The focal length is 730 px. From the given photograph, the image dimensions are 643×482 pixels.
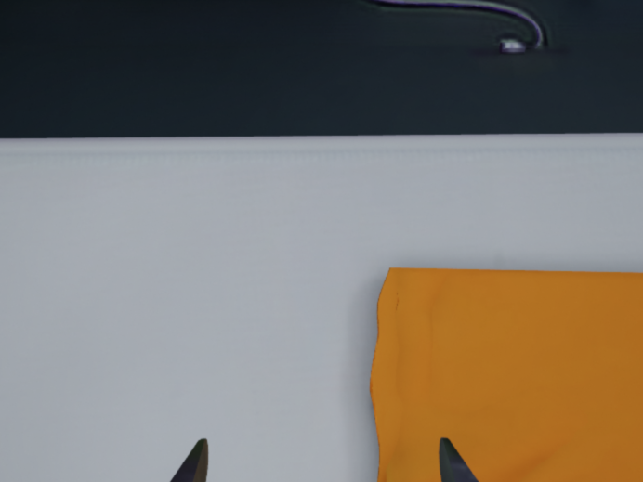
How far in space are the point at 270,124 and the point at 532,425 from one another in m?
1.107

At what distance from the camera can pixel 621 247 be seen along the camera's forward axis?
11.96 inches

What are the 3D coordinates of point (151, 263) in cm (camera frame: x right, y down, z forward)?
(-7.0, 0.9, 30.1)

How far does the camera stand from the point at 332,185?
32.0 centimetres

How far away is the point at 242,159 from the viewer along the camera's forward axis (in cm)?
32.8

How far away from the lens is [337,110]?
132.9 centimetres

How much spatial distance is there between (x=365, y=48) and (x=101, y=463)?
1243 mm

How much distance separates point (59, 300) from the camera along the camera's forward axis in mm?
292

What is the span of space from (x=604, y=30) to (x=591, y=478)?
1363 mm

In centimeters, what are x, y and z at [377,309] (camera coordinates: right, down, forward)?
(2.1, 2.6, 27.7)

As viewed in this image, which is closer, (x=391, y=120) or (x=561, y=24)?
(x=391, y=120)

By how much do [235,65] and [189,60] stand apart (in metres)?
0.090

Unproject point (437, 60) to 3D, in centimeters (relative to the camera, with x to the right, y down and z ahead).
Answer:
(22.0, -34.3, 139.0)

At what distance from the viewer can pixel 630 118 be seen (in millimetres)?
1316

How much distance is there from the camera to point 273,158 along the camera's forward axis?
1.076ft

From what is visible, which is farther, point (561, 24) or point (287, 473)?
point (561, 24)

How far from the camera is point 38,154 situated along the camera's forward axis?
330mm

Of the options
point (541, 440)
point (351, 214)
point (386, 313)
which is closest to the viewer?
point (541, 440)

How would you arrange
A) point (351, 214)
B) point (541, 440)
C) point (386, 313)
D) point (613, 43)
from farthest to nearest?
point (613, 43) → point (351, 214) → point (386, 313) → point (541, 440)

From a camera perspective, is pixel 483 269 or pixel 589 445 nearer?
pixel 589 445

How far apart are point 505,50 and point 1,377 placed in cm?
127.2

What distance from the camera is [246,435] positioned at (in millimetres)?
264

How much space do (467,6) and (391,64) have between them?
0.218 meters
